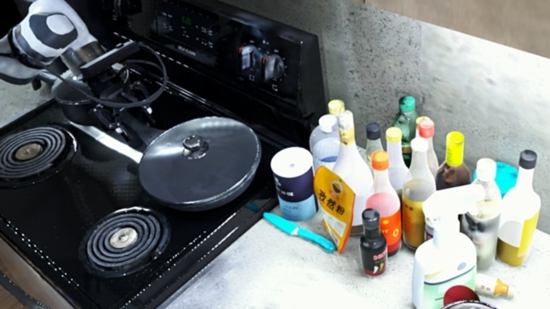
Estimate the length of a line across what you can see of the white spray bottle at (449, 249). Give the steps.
Actual size: about 9.5 cm
Opposite edges: (419, 246), (475, 252)
Size in pixels = sqrt((475 - 419)^2 + (252 - 246)^2) = 56 px
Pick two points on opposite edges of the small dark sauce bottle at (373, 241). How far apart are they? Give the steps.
Actual size: about 5.2 cm
Opposite edges: (358, 242), (386, 241)
Size in pixels = sqrt((386 - 358)^2 + (242 - 241)^2) = 28 px
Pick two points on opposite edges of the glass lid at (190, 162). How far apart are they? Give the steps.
Actual size: about 26.5 cm
Opposite edges: (138, 180), (258, 141)
Size in pixels = sqrt((258 - 138)^2 + (180 - 141)^2) = 126 px
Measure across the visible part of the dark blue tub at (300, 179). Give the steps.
Actual size: about 16.1 cm
Opposite edges: (289, 147), (300, 221)
Size in pixels = sqrt((300 - 289)^2 + (221 - 147)^2) = 75 px
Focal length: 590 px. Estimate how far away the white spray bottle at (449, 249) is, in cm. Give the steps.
Depth = focal length * actual size / size in pixels = 590 * 9.5 / 56 = 100.1 cm
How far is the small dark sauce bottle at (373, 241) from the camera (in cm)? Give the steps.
Depth = focal length * actual size / size in pixels = 590 * 5.2 / 28 = 109.6 cm
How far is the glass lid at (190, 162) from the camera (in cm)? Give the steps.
Depth = focal length * actual size / size in pixels = 590 * 26.5 / 126 = 124.1 cm
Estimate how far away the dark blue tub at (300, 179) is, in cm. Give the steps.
Depth = focal length * actual size / size in pixels = 590 * 16.1 / 75 = 126.7 cm
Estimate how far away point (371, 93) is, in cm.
130.3
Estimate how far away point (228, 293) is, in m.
1.154
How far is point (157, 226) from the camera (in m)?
1.227
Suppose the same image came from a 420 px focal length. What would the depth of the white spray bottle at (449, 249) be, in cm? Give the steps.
Depth = focal length * actual size / size in pixels = 420 * 9.5 / 56 = 71.2 cm
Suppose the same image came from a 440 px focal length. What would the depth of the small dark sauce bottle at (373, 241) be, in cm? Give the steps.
Depth = focal length * actual size / size in pixels = 440 * 5.2 / 28 = 81.7 cm
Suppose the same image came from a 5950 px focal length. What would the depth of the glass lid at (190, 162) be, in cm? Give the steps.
Depth = focal length * actual size / size in pixels = 5950 * 26.5 / 126 = 1251.4 cm
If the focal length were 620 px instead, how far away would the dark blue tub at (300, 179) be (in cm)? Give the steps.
Depth = focal length * actual size / size in pixels = 620 * 16.1 / 75 = 133.1 cm
